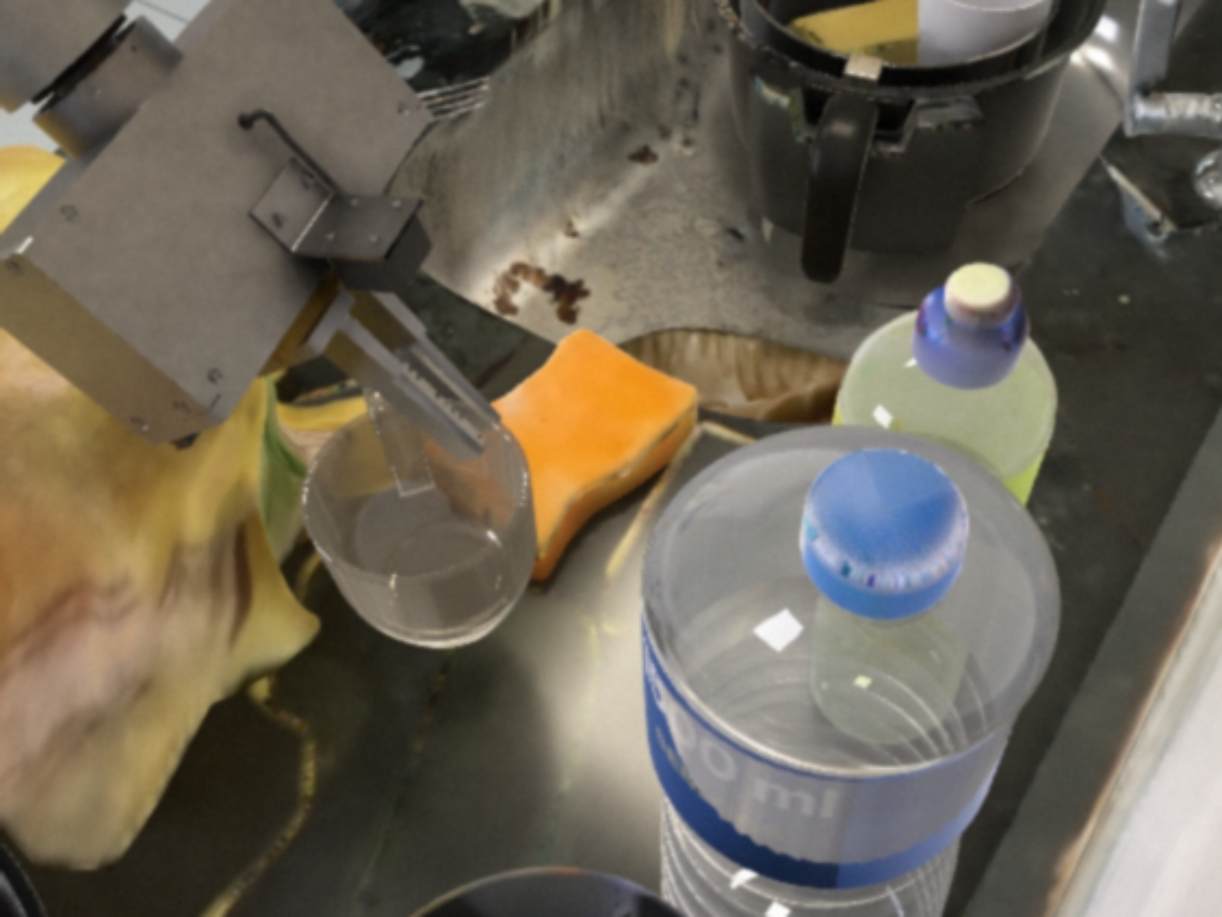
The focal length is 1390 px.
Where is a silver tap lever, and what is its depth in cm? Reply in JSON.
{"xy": [1151, 53], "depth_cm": 67.8}
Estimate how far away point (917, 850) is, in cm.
32.5
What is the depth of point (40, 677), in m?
0.445
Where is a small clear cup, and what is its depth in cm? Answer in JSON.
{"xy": [362, 495], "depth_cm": 52.0}
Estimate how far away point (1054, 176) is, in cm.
95.4
